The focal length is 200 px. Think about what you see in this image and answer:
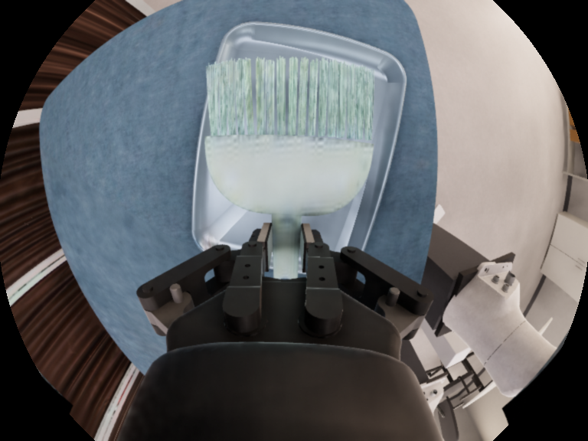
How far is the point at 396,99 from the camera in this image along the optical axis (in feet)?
0.57

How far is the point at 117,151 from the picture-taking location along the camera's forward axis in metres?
0.19

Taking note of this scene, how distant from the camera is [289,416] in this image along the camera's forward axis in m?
0.02

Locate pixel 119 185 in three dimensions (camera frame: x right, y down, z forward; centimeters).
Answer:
(-24.4, -4.9, 20.9)

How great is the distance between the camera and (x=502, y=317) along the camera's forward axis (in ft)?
0.59

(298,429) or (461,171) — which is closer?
(298,429)

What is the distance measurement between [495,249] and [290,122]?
201.3 cm

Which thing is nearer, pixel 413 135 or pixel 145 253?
pixel 413 135

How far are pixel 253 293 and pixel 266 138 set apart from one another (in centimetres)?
10.3

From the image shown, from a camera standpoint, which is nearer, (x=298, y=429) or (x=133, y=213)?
(x=298, y=429)

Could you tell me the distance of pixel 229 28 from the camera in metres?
0.15

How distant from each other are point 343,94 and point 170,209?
22.8 centimetres

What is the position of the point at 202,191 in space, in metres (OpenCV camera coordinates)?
(-0.100, -0.032, 0.206)

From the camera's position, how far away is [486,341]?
0.18 metres

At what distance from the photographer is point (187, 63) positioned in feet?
0.54

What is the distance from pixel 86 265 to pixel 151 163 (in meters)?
0.30

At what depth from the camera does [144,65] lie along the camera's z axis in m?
0.16

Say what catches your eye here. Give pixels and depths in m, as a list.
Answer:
- hand brush [245,171]: 0.137 m
